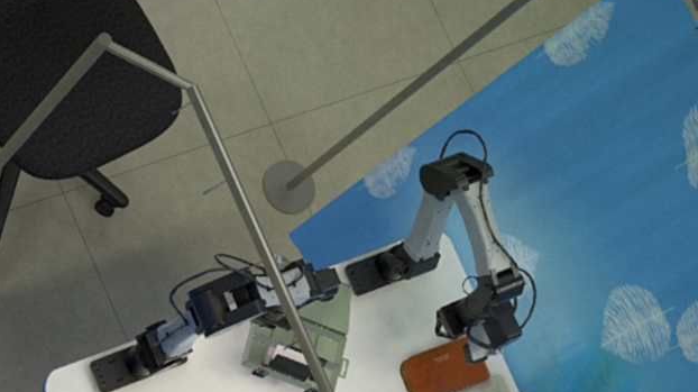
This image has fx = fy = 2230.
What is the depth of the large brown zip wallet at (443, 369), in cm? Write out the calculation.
True size ≈ 10.2 cm
Edges: (434, 347), (452, 391)
Size in the image = √((452 − 434)² + (391 − 347)²) = 48 px
Distance = focal length × true size / size in the image = 2230 × 10.2 / 48 = 473.9 cm
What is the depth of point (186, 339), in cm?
419.8
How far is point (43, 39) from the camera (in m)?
4.846
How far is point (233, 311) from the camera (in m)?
4.064
